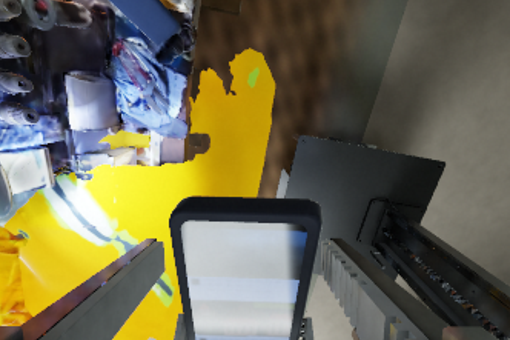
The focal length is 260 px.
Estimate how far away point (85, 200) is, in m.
0.402
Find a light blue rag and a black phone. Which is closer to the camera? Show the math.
Light blue rag: pixel (137, 119), depth ≈ 45.1 cm
Black phone: pixel (221, 265), depth ≈ 15.0 cm
Compare the depths: 15.0 < 45.1
Closer: black phone
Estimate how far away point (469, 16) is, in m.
1.010
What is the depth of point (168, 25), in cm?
37.5
